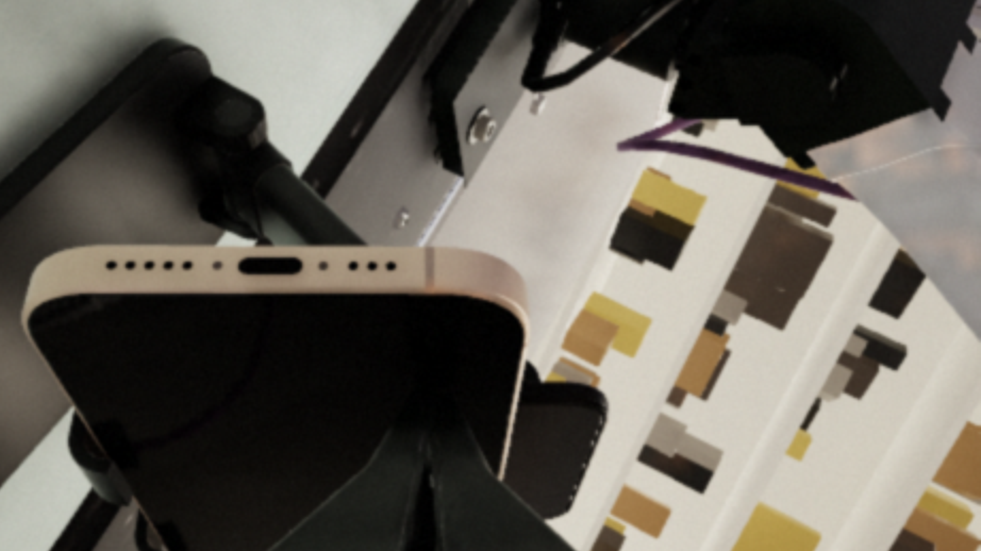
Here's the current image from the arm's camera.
1. How far is the fingertip position from pixel (x=26, y=237), in meters?
0.103 m
2. How far is pixel (x=132, y=167) from where the picture was taken, in meters?
0.220 m
3. If you want to line up with pixel (x=132, y=167), is it a left or a right move?
left
4. The gripper needs to line up with pixel (x=845, y=113); what side-to-side move does that take, in meters?
right: 0.152 m
5. How far forward along the gripper's axis does pixel (x=845, y=113) sit relative to the gripper's fingertips, in meters?
0.198 m
